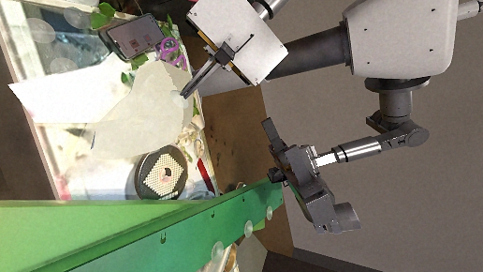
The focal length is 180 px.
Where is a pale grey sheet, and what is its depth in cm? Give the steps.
Location: (155, 109)
Edges: (120, 100), (174, 140)
Span in the image = sqrt((174 - 120)**2 + (140 - 100)**2) = 67 px
True span ~ 15.3 cm
Distance = focal length * true span / span in the image = 180 * 15.3 / 67 = 41.1 cm
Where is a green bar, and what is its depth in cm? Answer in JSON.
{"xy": [34, 227], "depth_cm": 25.1}
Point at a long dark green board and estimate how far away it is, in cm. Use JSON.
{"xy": [158, 262], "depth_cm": 32.9}
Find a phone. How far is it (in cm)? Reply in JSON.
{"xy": [125, 37], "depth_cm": 43.4}
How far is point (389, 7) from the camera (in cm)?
51.7
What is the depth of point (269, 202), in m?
0.657
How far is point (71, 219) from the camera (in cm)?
28.2
